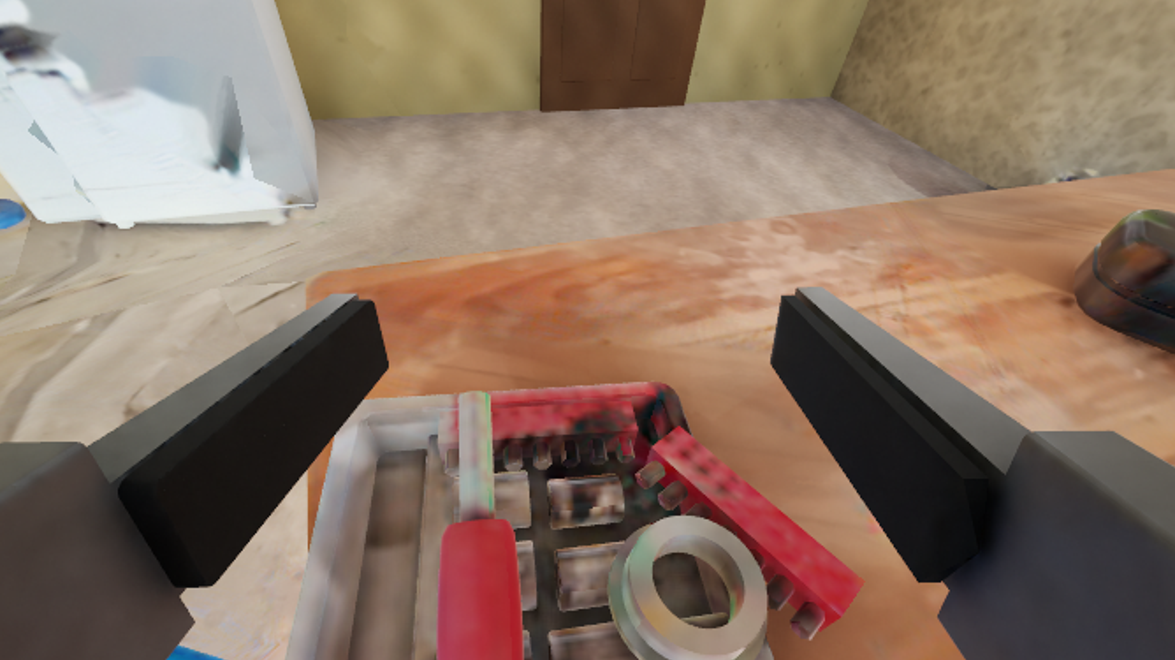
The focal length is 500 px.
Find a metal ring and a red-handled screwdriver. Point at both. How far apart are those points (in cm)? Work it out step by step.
Metal ring: pixel (748, 623), depth ~ 11.4 cm
Red-handled screwdriver: pixel (472, 560), depth ~ 10.2 cm
Offset in the image plane ~ 6.3 cm
Depth offset = 11.4 - 10.2 = 1.2 cm
Straight-line distance = sqrt(offset in the image plane**2 + depth offset**2) = sqrt(6.3**2 + 1.2**2) = 6.4 cm
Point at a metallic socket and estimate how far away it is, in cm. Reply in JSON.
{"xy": [593, 648], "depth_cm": 11.8}
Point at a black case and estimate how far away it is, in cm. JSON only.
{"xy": [1167, 282], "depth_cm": 25.2}
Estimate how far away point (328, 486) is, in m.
0.144
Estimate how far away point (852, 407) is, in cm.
5.6
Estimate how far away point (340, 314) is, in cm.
7.3
